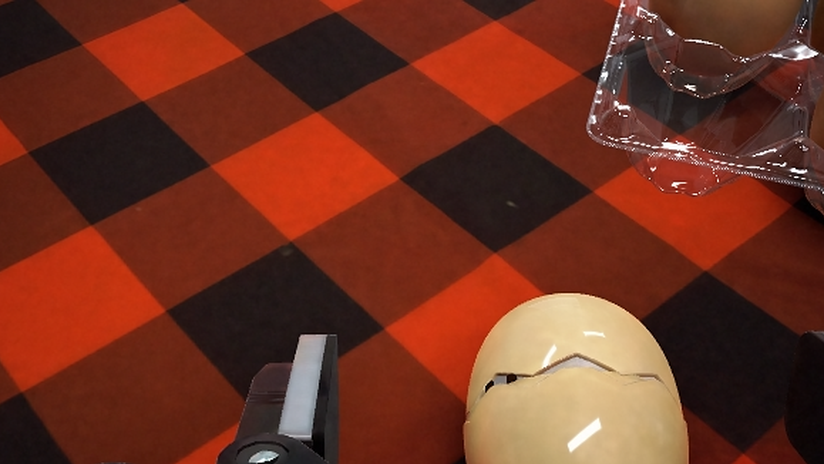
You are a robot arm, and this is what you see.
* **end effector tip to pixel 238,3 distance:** 21 cm.
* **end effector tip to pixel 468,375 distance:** 5 cm.
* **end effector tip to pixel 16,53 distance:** 23 cm.
